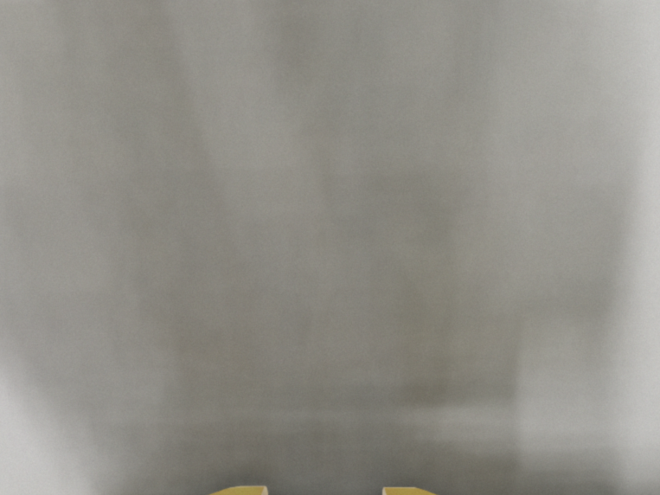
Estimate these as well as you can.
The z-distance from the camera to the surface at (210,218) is 9.8 cm.
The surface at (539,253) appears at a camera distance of 10.0 cm.
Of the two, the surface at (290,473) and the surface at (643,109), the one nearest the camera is the surface at (643,109).
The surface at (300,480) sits 12.0 cm from the camera.
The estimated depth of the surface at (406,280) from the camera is 10.2 cm.
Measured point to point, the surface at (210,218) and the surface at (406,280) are 3.2 cm apart.
